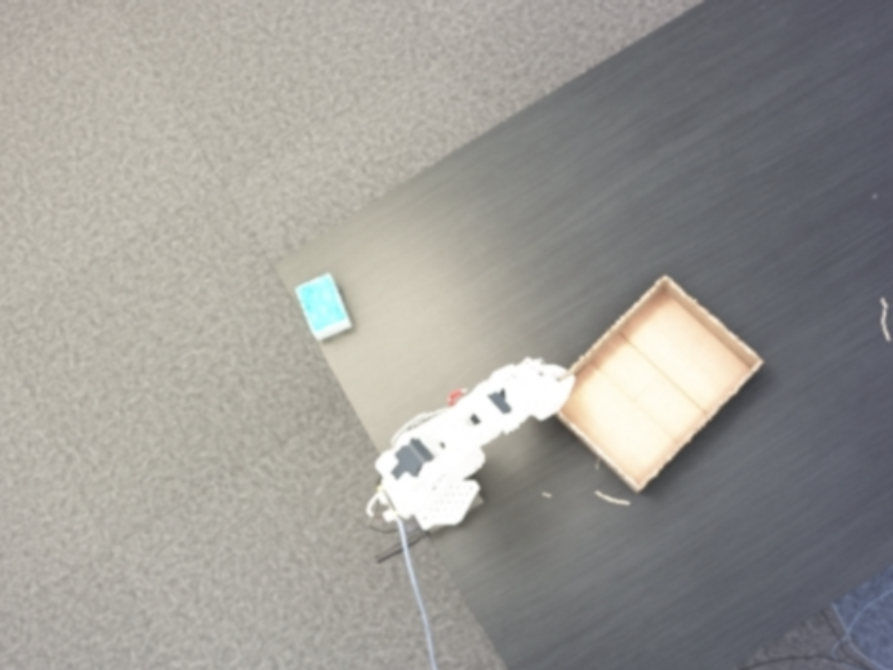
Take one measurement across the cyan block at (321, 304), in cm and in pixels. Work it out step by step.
Physical size ≈ 7.6 cm
Edges: (312, 281), (334, 333)
Apparent size = sqrt((334 - 312)^2 + (333 - 281)^2) = 56 px
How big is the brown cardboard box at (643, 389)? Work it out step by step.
Physical size ≈ 23.4 cm
Edges: (588, 446), (714, 317)
Apparent size = sqrt((714 - 588)^2 + (446 - 317)^2) = 180 px
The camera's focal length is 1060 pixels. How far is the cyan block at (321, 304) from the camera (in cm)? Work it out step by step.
Distance from the camera = focal length * physical size / apparent size = 1060 * 7.6 / 56 = 143.9 cm
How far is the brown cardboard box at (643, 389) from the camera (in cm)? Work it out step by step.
Distance from the camera = focal length * physical size / apparent size = 1060 * 23.4 / 180 = 137.8 cm
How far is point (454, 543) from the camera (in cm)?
136.0
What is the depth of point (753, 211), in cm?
142.8
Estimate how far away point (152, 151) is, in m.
2.047
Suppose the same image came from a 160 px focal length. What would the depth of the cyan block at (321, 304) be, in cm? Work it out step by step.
Distance from the camera = focal length * physical size / apparent size = 160 * 7.6 / 56 = 21.7 cm
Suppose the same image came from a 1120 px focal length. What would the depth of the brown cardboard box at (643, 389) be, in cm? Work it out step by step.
Distance from the camera = focal length * physical size / apparent size = 1120 * 23.4 / 180 = 145.6 cm
